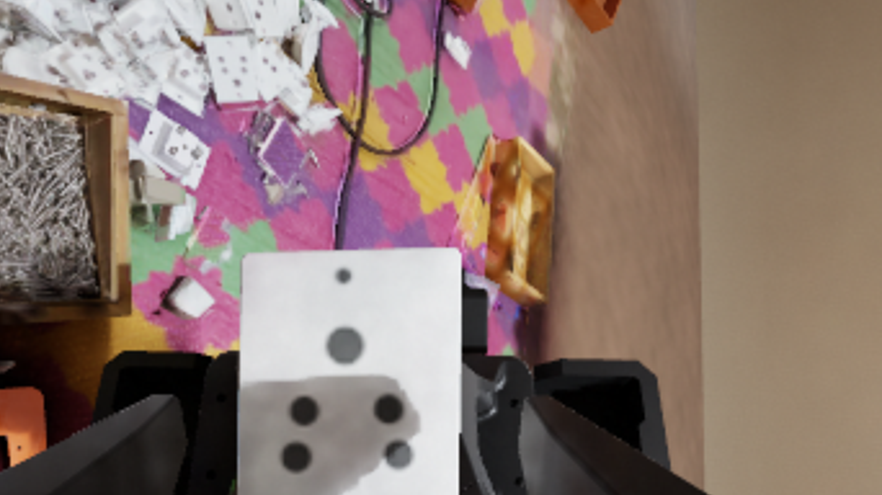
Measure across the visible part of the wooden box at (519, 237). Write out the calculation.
Physical size ≈ 25.2 cm
Opposite edges: (515, 301), (525, 142)
Size in pixels = √((525 - 515)² + (301 - 142)²) = 159 px
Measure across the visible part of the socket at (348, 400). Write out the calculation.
Physical size ≈ 4.2 cm
Opposite edges: (237, 400), (458, 400)
Size in pixels = 458 - 237 = 221 px
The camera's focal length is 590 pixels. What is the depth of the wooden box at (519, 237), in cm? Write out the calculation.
Depth = focal length · physical size / size in pixels = 590 · 25.2 / 159 = 93.5 cm
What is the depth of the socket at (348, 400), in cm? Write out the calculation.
Depth = focal length · physical size / size in pixels = 590 · 4.2 / 221 = 11.2 cm
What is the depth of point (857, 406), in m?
1.588
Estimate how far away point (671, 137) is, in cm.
177.6
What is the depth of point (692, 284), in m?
1.837
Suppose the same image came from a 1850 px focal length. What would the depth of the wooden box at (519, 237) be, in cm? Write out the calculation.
Depth = focal length · physical size / size in pixels = 1850 · 25.2 / 159 = 293.2 cm
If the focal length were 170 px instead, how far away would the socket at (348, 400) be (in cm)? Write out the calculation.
Depth = focal length · physical size / size in pixels = 170 · 4.2 / 221 = 3.2 cm
